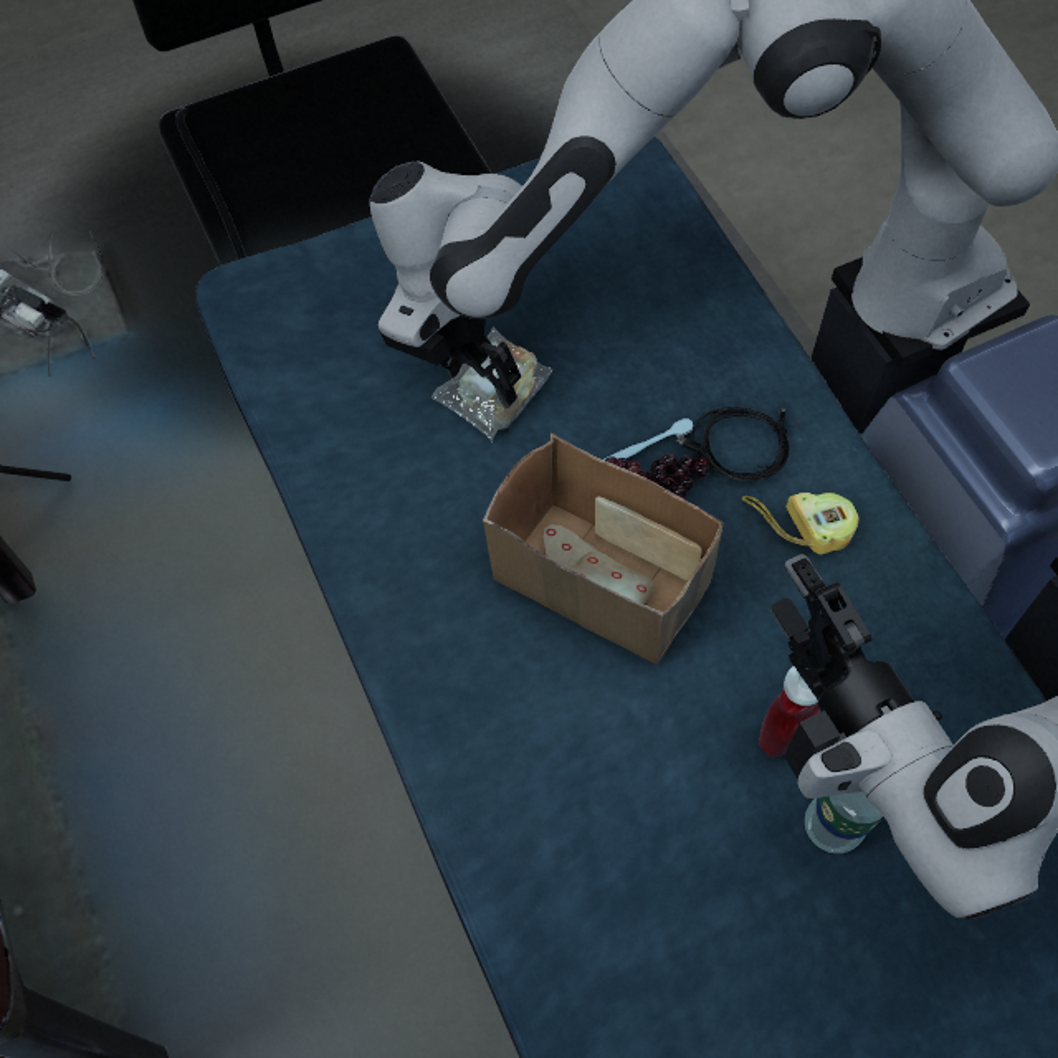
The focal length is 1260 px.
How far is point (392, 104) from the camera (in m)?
2.35
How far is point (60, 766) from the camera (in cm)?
222.3
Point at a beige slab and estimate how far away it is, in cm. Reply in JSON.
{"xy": [627, 526], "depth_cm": 148.7}
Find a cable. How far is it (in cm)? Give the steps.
Pixel: (784, 438)
Edges: (679, 443), (788, 443)
Apparent span = 788 − 679 = 109 px
Actual span ≈ 14.0 cm
Distance from the camera = focal length × actual span ÷ apparent span = 1260 × 14.0 ÷ 109 = 161.8 cm
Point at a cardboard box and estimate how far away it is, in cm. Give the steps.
Pixel: (551, 476)
Edges: (497, 490), (700, 598)
Apparent span = √((700 − 497)² + (598 − 490)²) = 230 px
Actual span ≈ 26.7 cm
Distance from the camera = focal length × actual span ÷ apparent span = 1260 × 26.7 ÷ 230 = 146.3 cm
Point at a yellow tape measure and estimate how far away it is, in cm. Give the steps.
Pixel: (837, 523)
Edges: (800, 492), (800, 545)
Apparent span = 545 − 492 = 53 px
Actual span ≈ 6.6 cm
Distance from the camera = focal length × actual span ÷ apparent span = 1260 × 6.6 ÷ 53 = 156.9 cm
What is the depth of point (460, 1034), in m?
1.99
